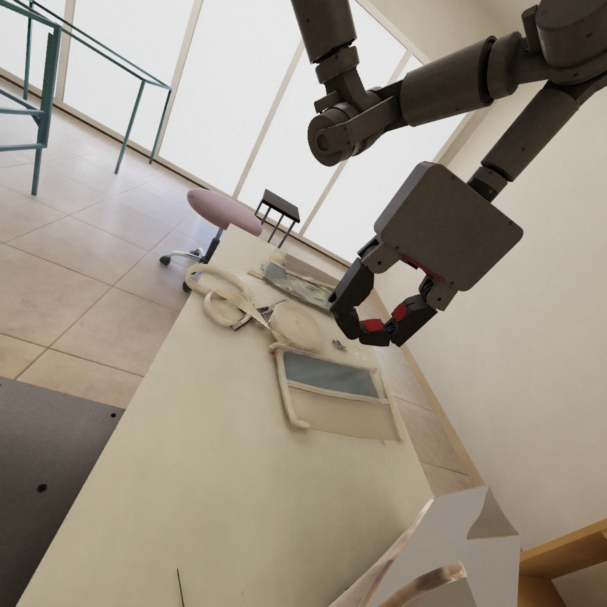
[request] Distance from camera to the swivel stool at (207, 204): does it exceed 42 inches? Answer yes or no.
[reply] Yes.
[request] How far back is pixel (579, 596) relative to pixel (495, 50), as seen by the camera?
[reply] 33.3 inches.
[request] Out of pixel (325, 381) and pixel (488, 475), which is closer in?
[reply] Pixel (325, 381).
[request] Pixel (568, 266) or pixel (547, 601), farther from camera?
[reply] Pixel (568, 266).
